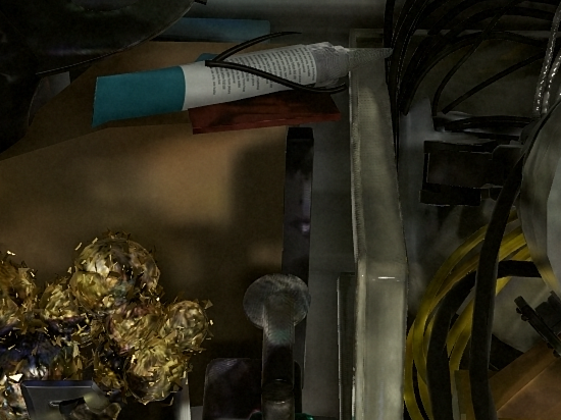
Can you see whether the spot at (322, 410) or the gold tinsel at pixel (36, 370) is farther from the camera? -> spot at (322, 410)
Need the closer of the coiled black cables at pixel (410, 11) and the spot at (64, 385) to the camera. -> spot at (64, 385)
Can you tell me whether the spot at (374, 311) or the spot at (526, 415) is closer to the camera? -> spot at (526, 415)
How far away from the viewer does the spot at (159, 356) sit (centimeters)? Leave out the unit. -> 39.6
Tell me if the spot at (411, 209) is farther away than the spot at (72, 336). -> Yep.
